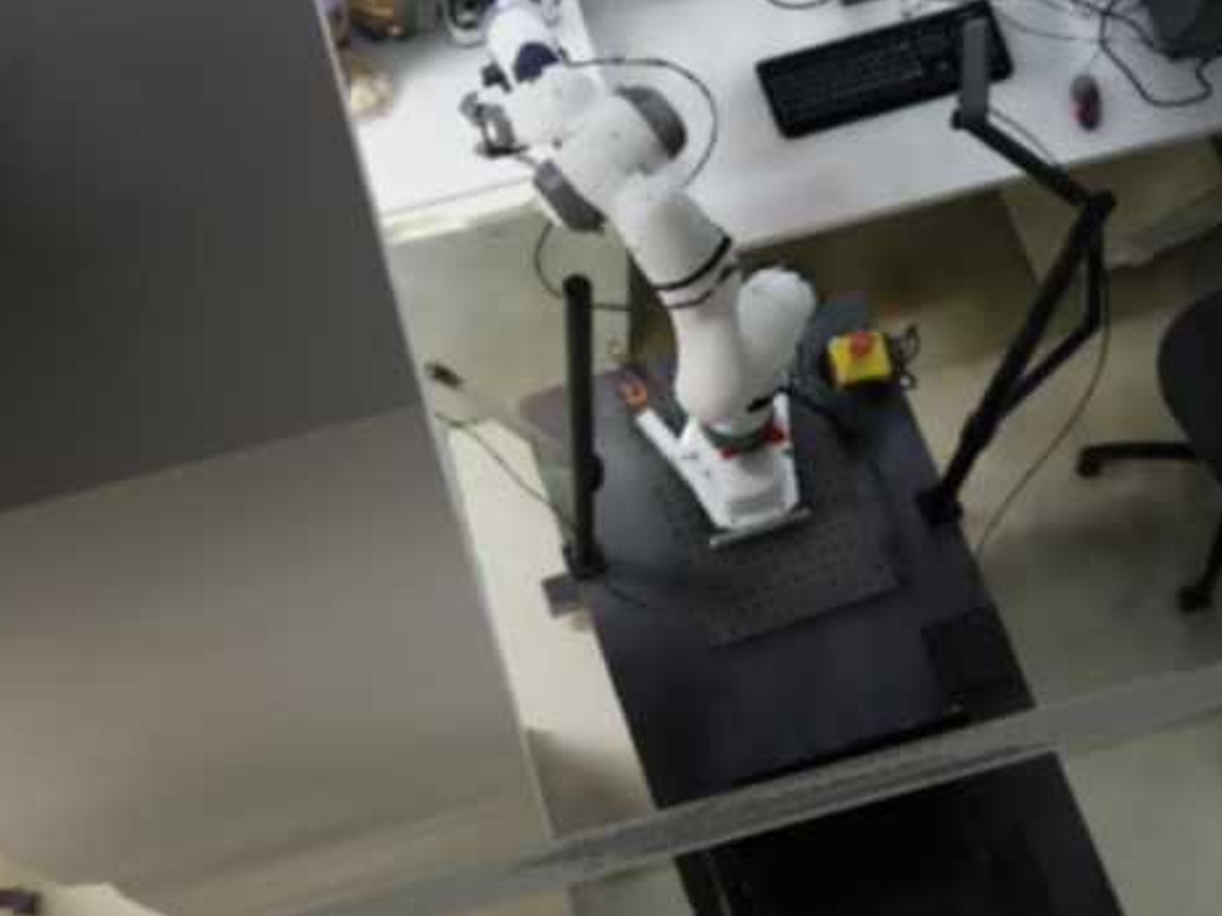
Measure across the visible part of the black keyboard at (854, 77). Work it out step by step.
Real size ≈ 45.1 cm
Endpoints: (768, 102), (1002, 37)
Size in pixels = √((1002 - 768)² + (102 - 37)²) = 243 px
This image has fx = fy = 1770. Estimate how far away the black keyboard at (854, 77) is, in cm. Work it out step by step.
Distance = focal length × real size / size in pixels = 1770 × 45.1 / 243 = 328.5 cm
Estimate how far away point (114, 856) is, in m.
1.812
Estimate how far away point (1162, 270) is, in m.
3.887
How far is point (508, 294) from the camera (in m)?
3.323
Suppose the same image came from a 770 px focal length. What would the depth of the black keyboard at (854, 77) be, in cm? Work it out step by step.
Distance = focal length × real size / size in pixels = 770 × 45.1 / 243 = 142.9 cm
